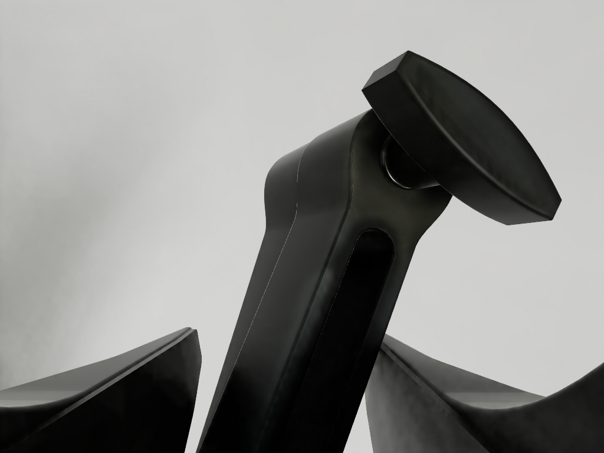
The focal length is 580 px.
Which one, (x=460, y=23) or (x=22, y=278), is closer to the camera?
(x=22, y=278)

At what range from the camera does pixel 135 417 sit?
89 millimetres

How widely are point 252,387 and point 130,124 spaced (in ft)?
0.844

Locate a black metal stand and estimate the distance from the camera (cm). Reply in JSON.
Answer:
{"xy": [364, 219], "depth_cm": 10.9}

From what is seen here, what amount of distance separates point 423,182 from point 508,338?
36.1 cm

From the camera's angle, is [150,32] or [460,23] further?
[460,23]

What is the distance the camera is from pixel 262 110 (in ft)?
1.202

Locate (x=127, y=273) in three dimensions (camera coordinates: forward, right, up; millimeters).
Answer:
(326, -97, -26)

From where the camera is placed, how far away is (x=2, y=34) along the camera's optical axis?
1.018 feet

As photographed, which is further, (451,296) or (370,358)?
(451,296)

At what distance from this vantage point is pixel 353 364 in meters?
0.106

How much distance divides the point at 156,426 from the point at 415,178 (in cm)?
6.3

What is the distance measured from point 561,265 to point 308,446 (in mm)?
404

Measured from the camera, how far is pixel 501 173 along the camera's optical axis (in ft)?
0.310

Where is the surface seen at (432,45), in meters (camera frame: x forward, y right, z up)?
(0.424, 0.095, 0.131)

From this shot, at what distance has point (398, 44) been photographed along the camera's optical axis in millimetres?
412

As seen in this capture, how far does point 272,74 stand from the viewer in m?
0.371

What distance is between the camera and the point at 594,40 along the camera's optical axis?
1.617 ft
